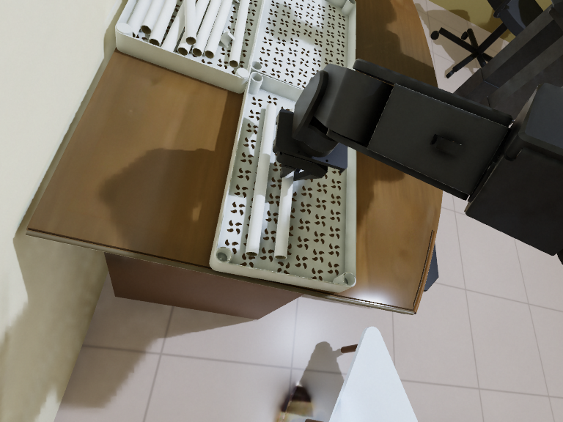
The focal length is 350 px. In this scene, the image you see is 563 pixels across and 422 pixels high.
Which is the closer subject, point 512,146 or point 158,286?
point 512,146

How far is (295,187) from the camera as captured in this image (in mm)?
557

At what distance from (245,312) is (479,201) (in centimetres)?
95.9

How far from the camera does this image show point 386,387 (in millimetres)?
1051

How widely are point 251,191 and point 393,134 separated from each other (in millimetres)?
266

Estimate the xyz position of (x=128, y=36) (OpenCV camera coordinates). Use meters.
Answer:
(-0.219, -0.252, 0.531)

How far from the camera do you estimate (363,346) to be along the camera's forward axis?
108.0 centimetres

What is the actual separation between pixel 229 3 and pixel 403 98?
1.648 feet

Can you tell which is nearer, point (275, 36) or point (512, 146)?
point (512, 146)

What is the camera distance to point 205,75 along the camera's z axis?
577mm

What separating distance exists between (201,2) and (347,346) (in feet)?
3.636

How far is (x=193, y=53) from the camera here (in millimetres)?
596

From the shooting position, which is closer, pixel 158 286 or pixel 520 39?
pixel 520 39

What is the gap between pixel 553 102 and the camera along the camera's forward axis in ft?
0.816

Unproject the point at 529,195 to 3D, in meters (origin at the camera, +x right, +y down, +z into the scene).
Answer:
(0.187, -0.012, 0.250)

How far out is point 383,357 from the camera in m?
1.088

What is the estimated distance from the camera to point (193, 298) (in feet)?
3.394
